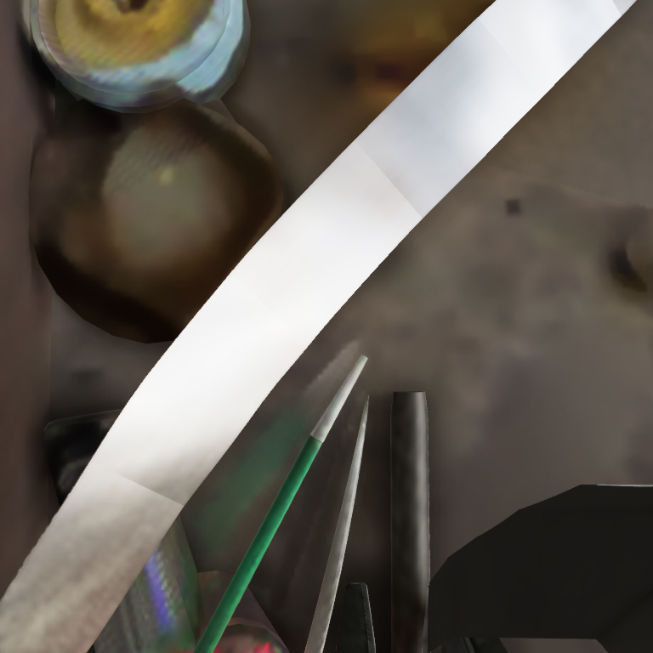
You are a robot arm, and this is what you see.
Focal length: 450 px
**Answer this for the image: the thin green rod @ (221, 624) closer to the camera than the long silver strip @ (167, 457)?
A) No B) Yes**
A

**Depth to the grey steel rod @ (413, 591), please.
A) 11 cm B) 32 cm C) 19 cm D) 54 cm**
A

**Find the real distance, not the image one, between the grey steel rod @ (413, 591) and the long silver strip @ (167, 457).
A) 7 cm B) 4 cm**
A

**Is the distance from the camera to point (319, 438) greater than the distance to point (610, 602)?
A) No B) Yes**
B

**What depth would a depth sensor at the camera report for point (398, 632)?
A) 11 cm B) 6 cm**
A

**For this image, determine the depth of point (319, 310).
A) 5 cm B) 18 cm C) 3 cm D) 10 cm**
D

